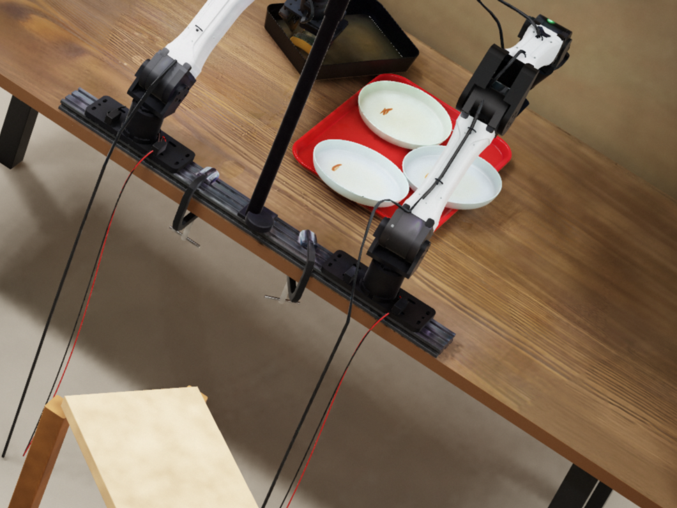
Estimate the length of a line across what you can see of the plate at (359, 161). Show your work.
Real size: about 18.2 cm
Opposite edges: (313, 150), (405, 196)
Apparent size = sqrt((405 - 313)^2 + (196 - 150)^2) = 103 px
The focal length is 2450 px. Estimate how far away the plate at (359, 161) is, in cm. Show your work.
Depth = focal length * real size / apparent size = 2450 * 18.2 / 103 = 432.9 cm
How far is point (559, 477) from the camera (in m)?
5.122
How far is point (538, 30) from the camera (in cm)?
419.9
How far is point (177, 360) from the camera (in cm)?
501.5
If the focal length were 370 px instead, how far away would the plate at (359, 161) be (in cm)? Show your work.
Depth = focal length * real size / apparent size = 370 * 18.2 / 103 = 65.4 cm
